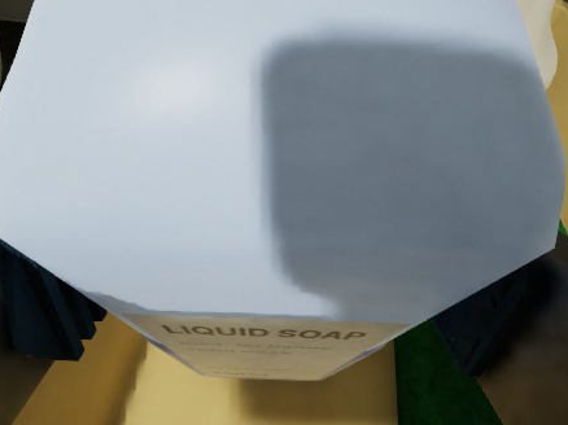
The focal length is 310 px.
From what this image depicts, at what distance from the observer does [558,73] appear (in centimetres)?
25.8

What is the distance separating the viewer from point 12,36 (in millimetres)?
323

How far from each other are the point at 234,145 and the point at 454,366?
6.32 inches

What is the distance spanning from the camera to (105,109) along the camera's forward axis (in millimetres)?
24

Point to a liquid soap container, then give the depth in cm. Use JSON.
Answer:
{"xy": [332, 88], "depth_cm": 2.4}

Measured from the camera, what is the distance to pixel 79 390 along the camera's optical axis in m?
0.123

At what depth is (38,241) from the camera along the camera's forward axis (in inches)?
1.14

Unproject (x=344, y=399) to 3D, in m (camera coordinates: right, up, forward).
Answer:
(0.029, -0.095, 0.157)

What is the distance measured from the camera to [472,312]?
4.8cm

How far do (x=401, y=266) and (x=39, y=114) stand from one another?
0.036 meters

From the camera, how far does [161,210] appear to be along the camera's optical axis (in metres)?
0.027

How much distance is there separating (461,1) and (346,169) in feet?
0.053

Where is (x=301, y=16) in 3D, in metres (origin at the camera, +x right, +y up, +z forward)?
(0.001, 0.015, 0.024)

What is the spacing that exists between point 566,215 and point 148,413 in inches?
11.22

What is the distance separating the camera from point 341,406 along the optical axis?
0.155 meters
